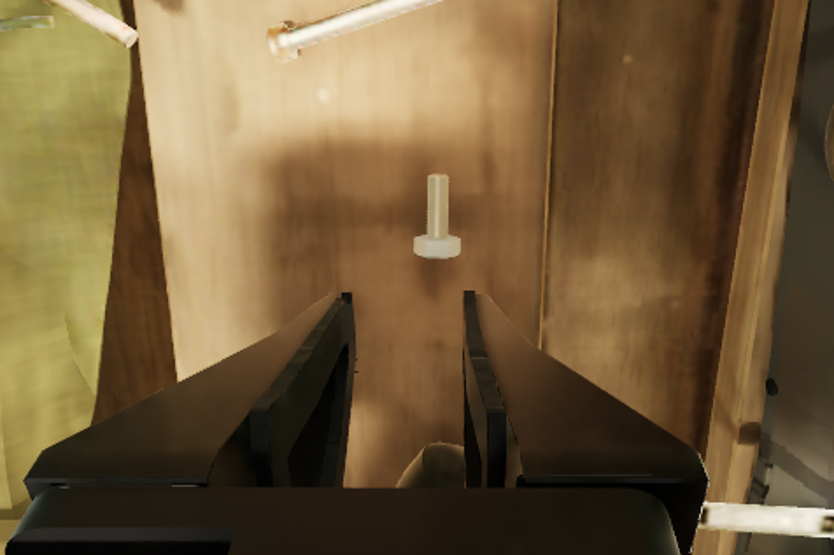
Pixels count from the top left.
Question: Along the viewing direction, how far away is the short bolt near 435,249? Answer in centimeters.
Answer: 16.8 centimetres

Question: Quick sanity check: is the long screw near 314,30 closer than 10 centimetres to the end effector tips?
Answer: yes

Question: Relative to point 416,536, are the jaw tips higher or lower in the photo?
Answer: higher

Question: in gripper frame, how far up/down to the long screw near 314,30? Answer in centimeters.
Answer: up 5.4 centimetres

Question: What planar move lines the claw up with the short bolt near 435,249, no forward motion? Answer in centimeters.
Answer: right 0.6 centimetres, up 0.8 centimetres

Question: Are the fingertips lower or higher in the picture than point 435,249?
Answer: lower

